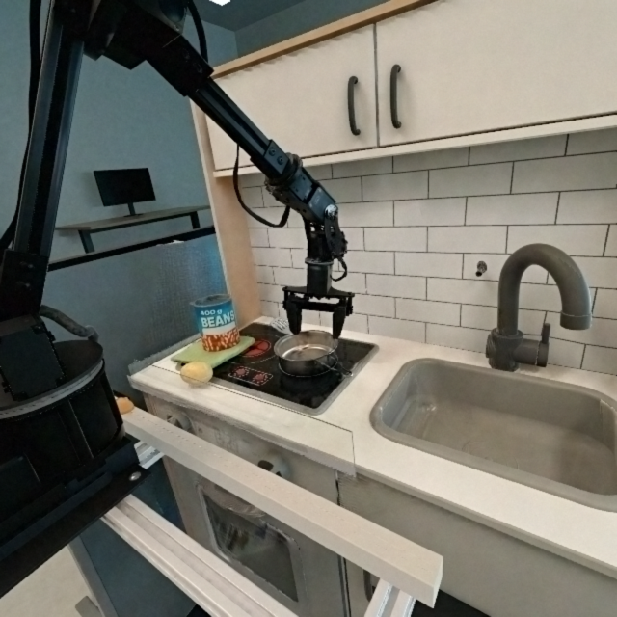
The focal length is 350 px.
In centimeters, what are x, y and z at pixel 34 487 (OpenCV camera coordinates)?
(-19.4, 12.6, 24.7)

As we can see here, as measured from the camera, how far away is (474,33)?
13.58 inches

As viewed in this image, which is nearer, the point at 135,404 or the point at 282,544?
the point at 282,544

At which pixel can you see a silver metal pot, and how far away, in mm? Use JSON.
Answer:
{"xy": [292, 351], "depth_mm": 567}

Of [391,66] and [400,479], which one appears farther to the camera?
[391,66]

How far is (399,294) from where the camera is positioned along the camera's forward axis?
1.826ft

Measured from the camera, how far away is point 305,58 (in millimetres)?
445

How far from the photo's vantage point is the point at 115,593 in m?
0.67

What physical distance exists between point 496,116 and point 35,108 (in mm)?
402

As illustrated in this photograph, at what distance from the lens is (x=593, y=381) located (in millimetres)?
428

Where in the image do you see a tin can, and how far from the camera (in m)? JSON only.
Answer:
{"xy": [214, 328], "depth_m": 0.565}

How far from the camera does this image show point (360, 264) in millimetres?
577

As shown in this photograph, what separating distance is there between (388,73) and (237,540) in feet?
2.31

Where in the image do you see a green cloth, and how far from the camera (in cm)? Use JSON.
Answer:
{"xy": [196, 348], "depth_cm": 60.1}

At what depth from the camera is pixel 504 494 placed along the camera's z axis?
29.9 cm

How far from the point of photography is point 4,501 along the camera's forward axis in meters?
0.23

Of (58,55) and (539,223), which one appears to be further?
(539,223)

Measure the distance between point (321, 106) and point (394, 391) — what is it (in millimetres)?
380

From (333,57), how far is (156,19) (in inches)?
9.94

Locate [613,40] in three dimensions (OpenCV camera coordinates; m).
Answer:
(0.259, -0.227, 0.297)

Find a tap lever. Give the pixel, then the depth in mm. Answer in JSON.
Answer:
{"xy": [543, 355], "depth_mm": 431}
